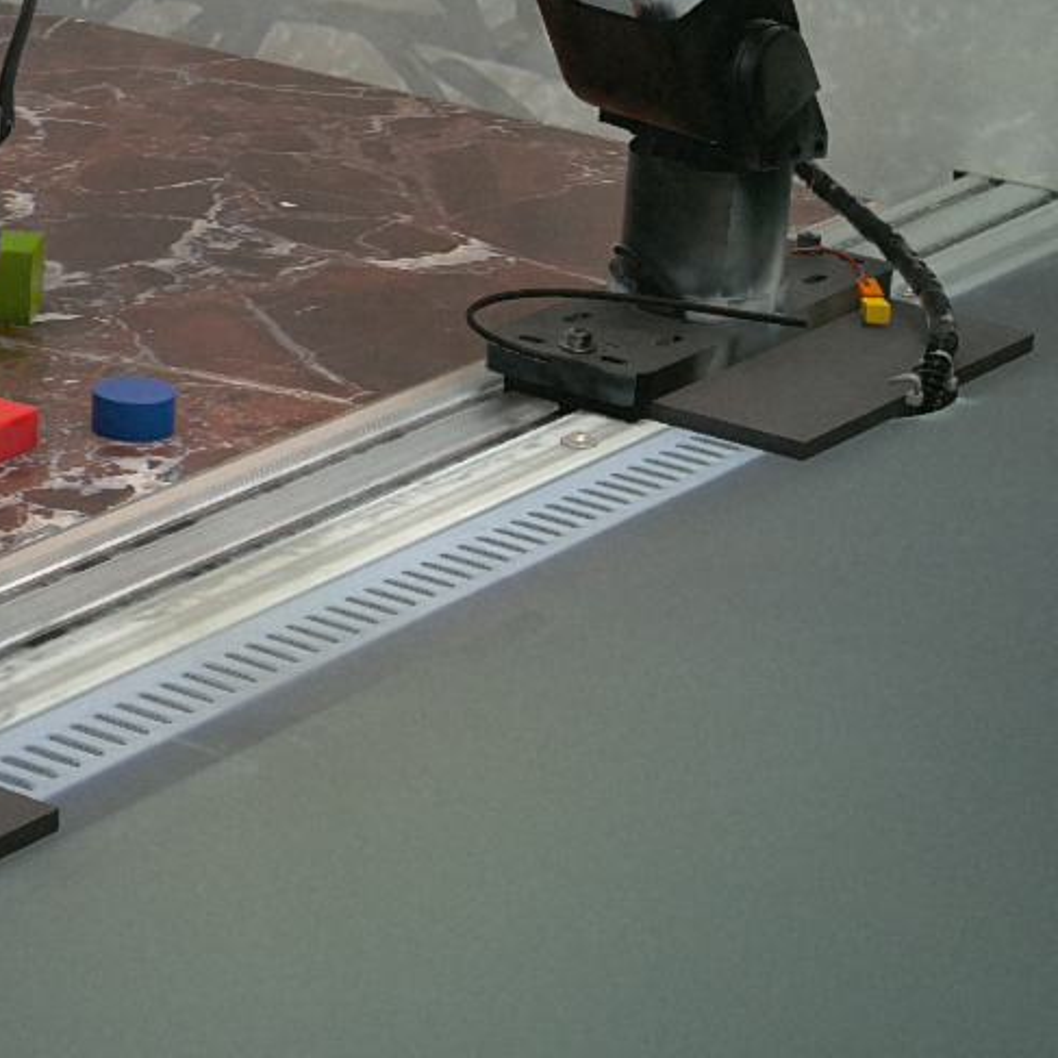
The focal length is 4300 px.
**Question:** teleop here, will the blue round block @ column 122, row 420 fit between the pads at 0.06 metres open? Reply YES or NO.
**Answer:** YES

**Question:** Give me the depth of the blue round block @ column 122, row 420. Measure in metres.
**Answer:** 1.53

